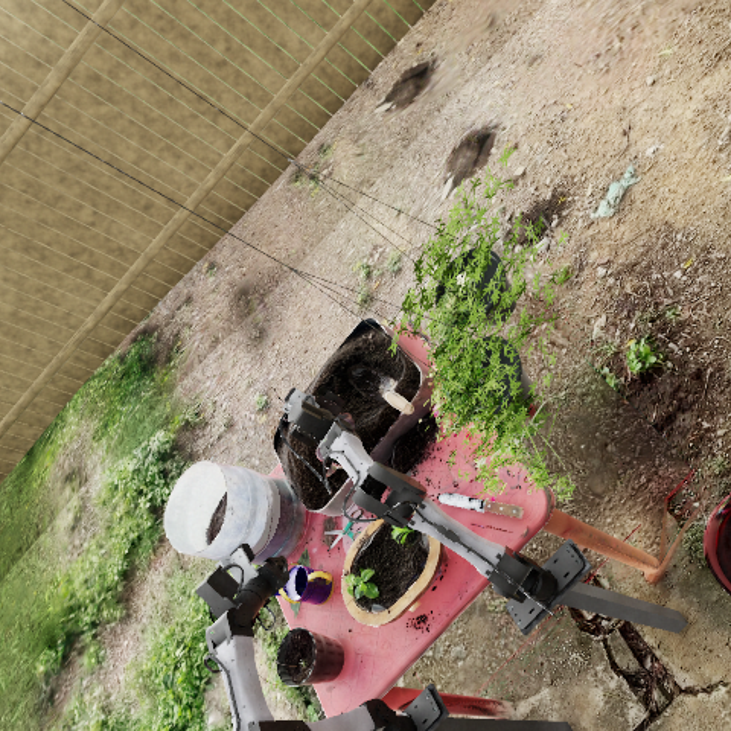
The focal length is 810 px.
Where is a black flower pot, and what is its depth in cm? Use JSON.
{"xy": [296, 654], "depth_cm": 195.3}
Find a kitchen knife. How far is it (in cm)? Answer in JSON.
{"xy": [520, 512], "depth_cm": 181.0}
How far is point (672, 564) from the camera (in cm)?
231.0
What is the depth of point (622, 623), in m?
2.342
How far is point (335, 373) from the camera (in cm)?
220.3
